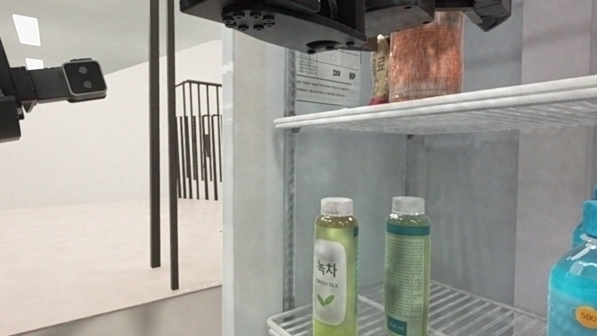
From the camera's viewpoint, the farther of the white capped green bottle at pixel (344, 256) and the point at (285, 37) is the white capped green bottle at pixel (344, 256).
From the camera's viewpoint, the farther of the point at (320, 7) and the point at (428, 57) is the point at (428, 57).
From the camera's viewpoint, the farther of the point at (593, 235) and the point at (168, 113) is the point at (168, 113).
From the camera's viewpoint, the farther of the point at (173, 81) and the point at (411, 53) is the point at (173, 81).
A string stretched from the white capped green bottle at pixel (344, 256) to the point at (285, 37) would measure 12 inches.
